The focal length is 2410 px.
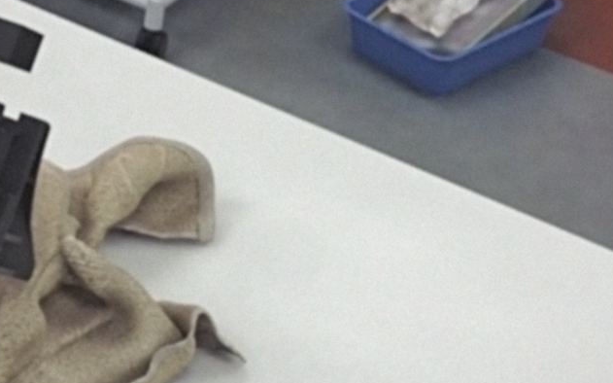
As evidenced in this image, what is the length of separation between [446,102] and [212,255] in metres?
1.766

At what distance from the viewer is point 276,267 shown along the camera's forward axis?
68.63 inches

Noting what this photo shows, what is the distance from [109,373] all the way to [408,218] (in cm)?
32.7

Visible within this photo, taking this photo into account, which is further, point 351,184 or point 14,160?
point 351,184

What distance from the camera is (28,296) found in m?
1.563

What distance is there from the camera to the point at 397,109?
3456 millimetres

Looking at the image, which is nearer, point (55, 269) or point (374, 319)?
point (55, 269)

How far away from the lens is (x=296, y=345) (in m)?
1.670

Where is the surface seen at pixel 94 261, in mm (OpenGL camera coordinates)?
(-140, -46, -1596)

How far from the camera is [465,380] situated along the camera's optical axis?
165.6cm

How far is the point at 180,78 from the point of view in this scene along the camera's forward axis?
194.4 cm

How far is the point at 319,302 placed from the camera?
5.621ft

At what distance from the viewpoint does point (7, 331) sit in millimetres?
1539

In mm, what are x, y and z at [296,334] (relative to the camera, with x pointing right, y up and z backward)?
(-7, -100, -1680)

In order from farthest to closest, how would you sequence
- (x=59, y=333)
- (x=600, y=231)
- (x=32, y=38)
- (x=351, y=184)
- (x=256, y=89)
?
(x=256, y=89)
(x=600, y=231)
(x=351, y=184)
(x=59, y=333)
(x=32, y=38)

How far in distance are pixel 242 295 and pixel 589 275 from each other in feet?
0.855

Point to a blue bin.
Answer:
(427, 72)

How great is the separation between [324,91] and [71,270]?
1879mm
